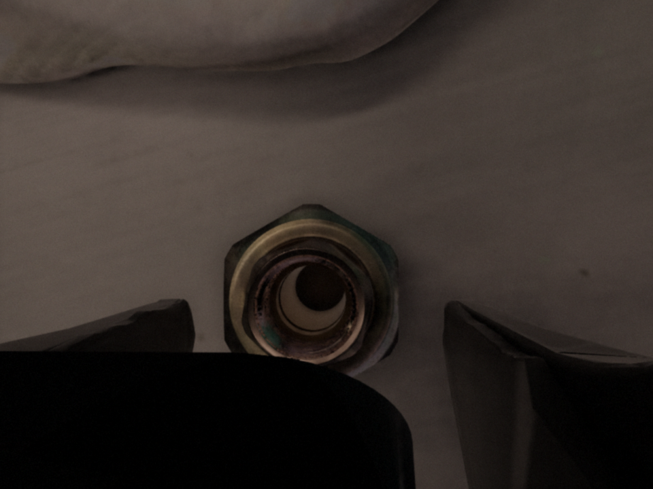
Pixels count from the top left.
Query: would 0.5 inches of forward travel leave the gripper short of the surface at 4,320
Return a boolean.
Result: True
Query: the surface at 481,100 less than 2.6 inches from the end effector fingertips
Return a boolean.
Result: False
Query: Should you shift left or right to be lined up with the surface at 549,159? Reply in plain English.
Result: That's right.
Query: quick check: the surface at 4,320 left or right of the tool tip
Reply in plain English.
Result: left
